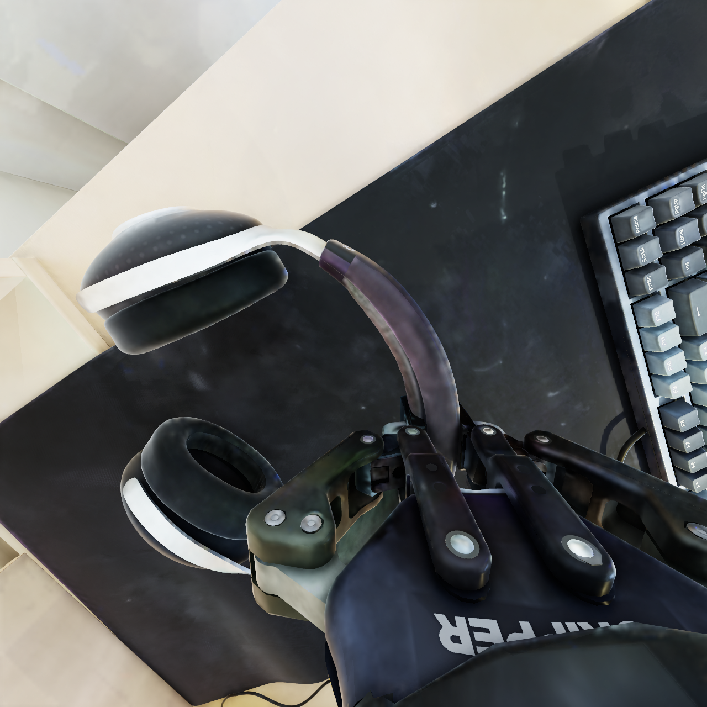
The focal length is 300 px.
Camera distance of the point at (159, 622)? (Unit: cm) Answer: 33.9 cm
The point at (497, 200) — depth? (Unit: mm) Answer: 218 mm
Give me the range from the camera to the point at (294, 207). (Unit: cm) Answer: 23.0 cm
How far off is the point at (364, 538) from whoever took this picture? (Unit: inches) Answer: 6.2 in
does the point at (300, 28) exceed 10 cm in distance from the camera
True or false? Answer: true
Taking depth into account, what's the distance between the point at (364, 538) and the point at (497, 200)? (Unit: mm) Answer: 238 mm
